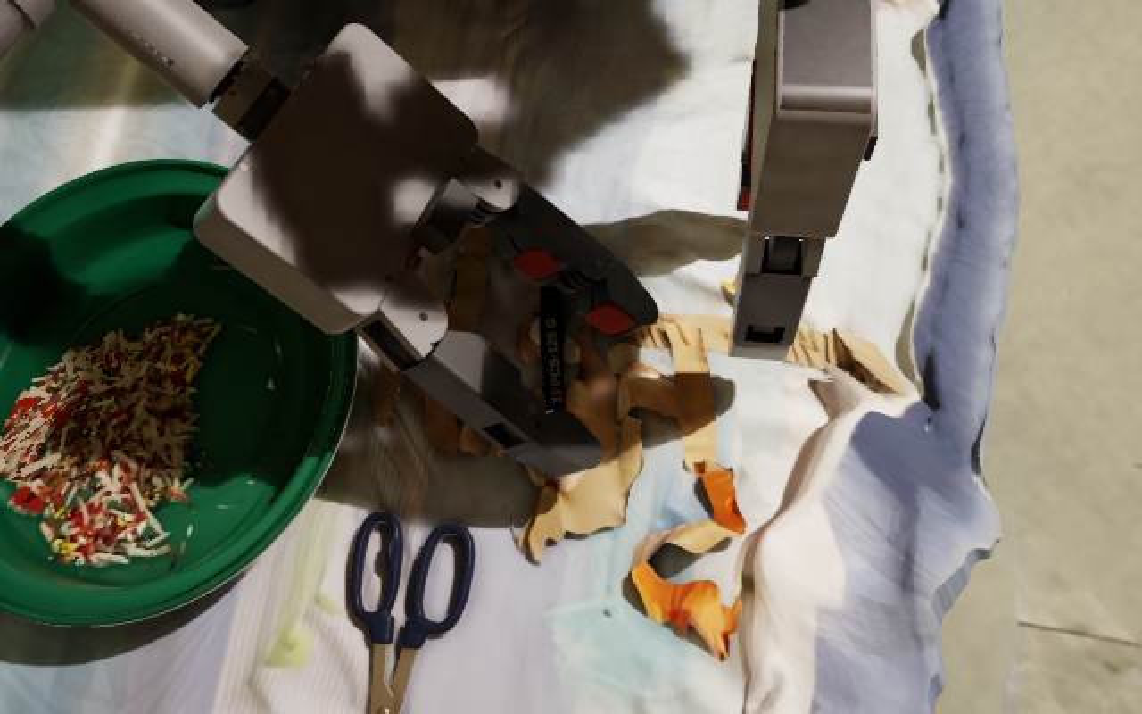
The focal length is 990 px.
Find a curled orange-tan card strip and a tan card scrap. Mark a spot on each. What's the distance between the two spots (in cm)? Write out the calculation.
Curled orange-tan card strip: at (698, 609), depth ≈ 68.4 cm
Tan card scrap: at (650, 388), depth ≈ 74.6 cm
Offset in the image plane ≈ 15.4 cm
Depth offset = 74.6 - 68.4 = 6.2 cm
Distance = sqrt(offset in the image plane^2 + depth offset^2) = sqrt(15.4^2 + 6.2^2) = 16.6 cm
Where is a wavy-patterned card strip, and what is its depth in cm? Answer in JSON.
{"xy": [853, 359], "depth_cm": 73.1}
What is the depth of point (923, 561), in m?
0.669
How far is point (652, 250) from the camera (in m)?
0.789
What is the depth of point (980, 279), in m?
0.750
